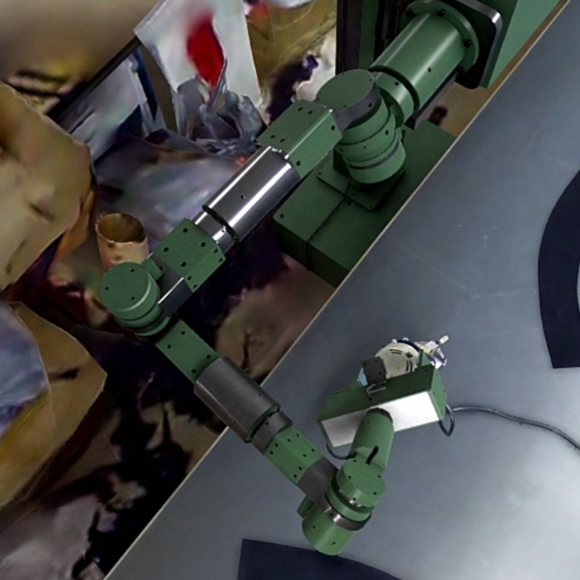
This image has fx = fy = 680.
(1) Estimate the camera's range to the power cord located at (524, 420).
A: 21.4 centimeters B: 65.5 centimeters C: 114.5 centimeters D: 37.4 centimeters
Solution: C: 114.5 centimeters
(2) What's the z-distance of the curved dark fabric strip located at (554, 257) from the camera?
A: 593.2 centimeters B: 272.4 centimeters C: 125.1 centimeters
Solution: C: 125.1 centimeters
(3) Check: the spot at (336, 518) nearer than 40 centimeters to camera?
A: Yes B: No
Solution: B: No
